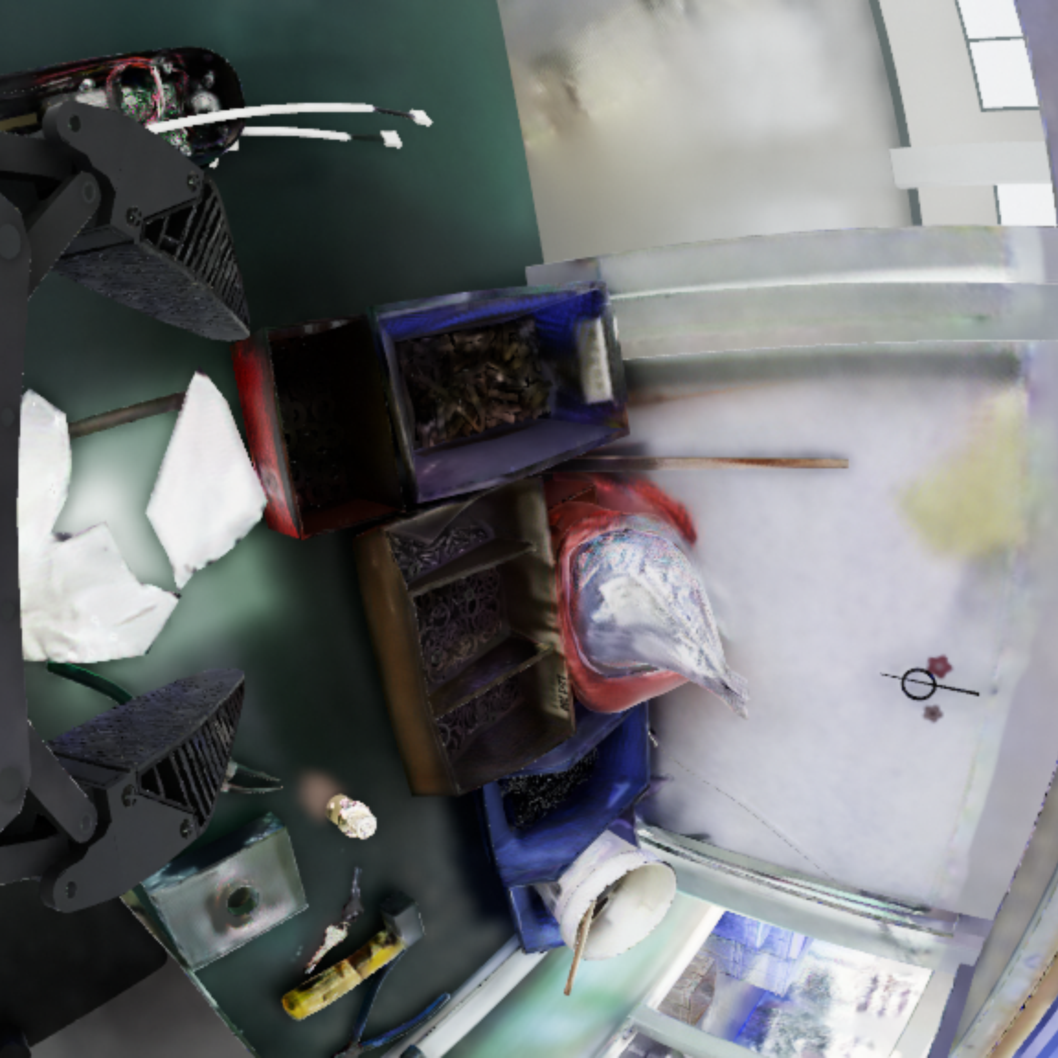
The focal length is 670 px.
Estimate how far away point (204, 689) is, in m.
0.16
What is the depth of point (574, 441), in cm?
49.6
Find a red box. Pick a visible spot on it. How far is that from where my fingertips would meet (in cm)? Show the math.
Where the fingertips would meet: at (256, 504), depth ≈ 19.5 cm
Red box: at (364, 443), depth ≈ 43.0 cm
Ahead = object depth − fingertip depth = 43.0 − 19.5 = 23.5 cm
Right of the fingertips ≈ -2.1 cm
Down from the fingertips ≈ -4.9 cm
Straight-line distance = √(ahead² + right² + down²) = √(23.5² + (-2.1)² + (-4.9)²) = 24.1 cm
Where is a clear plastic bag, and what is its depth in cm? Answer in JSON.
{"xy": [654, 605], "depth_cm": 50.1}
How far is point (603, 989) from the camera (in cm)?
84.8
